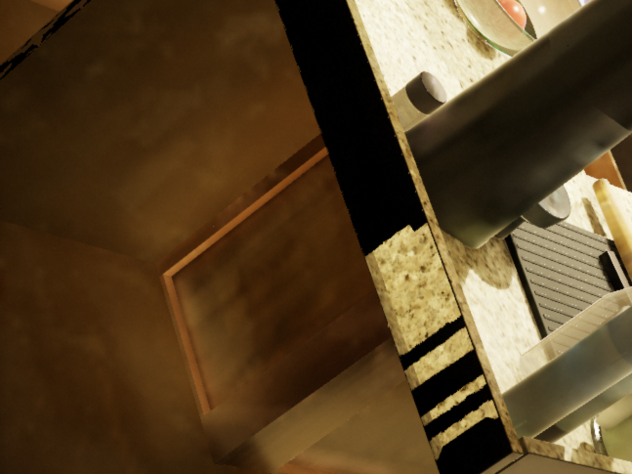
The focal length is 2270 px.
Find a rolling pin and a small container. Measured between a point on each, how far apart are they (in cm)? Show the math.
Rolling pin: at (623, 234), depth ~ 329.8 cm
Small container: at (418, 104), depth ~ 285.2 cm
Difference across the image ~ 35.6 cm
Depth difference = 329.8 - 285.2 = 44.6 cm
Total distance = sqrt(difference across the image**2 + depth difference**2) = sqrt(35.6**2 + 44.6**2) = 57.1 cm
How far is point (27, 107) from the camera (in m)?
3.414
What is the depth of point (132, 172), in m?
3.645
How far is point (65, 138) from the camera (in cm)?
351.1
